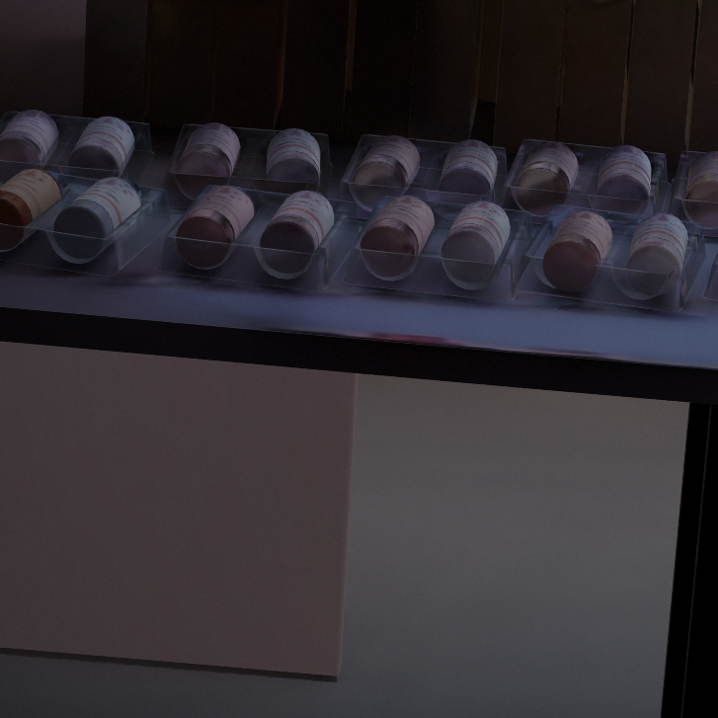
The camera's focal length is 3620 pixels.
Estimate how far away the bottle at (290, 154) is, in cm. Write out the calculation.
True size ≈ 2.8 cm
Edges: (267, 152), (319, 158)
Size in pixels = √((319 − 267)² + (158 − 152)²) = 52 px
Distance = focal length × true size / size in pixels = 3620 × 2.8 / 52 = 194.9 cm
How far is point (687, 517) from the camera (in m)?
2.329
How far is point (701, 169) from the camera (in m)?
1.932
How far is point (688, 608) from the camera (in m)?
2.349
